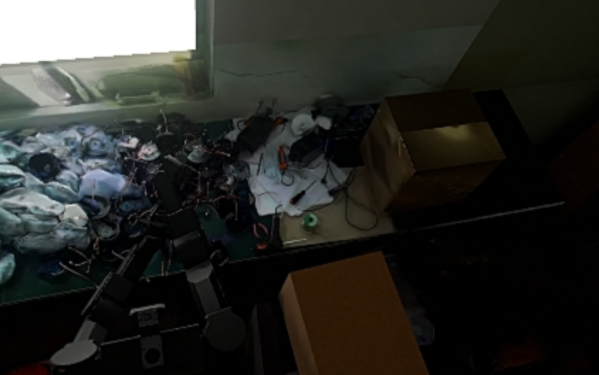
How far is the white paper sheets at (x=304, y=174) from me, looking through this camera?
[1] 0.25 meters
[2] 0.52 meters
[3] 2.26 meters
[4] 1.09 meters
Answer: 3
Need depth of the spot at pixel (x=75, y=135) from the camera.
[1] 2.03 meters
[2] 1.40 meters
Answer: 1
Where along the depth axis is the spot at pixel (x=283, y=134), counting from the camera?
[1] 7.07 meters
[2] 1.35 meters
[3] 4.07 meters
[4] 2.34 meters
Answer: 4
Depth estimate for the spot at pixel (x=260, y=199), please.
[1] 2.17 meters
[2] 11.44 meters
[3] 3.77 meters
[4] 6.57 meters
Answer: 1
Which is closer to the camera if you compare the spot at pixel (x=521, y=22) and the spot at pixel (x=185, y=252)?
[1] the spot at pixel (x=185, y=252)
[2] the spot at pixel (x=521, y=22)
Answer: 1
